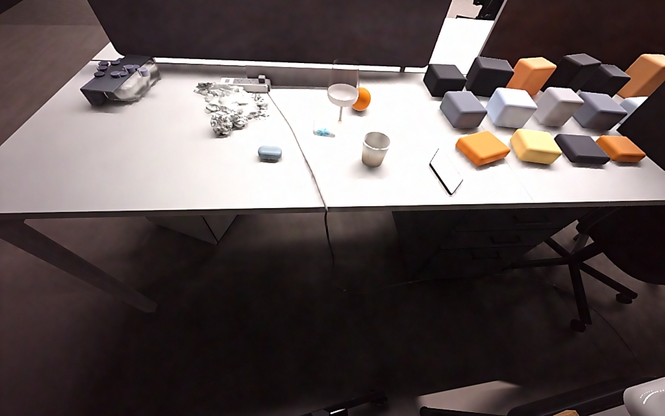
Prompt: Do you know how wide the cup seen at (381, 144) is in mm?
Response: 68 millimeters

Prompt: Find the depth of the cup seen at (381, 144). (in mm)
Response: 713 millimeters

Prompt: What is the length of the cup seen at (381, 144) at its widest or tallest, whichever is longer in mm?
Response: 98 millimeters

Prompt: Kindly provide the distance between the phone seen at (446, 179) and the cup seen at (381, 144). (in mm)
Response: 201 millimeters

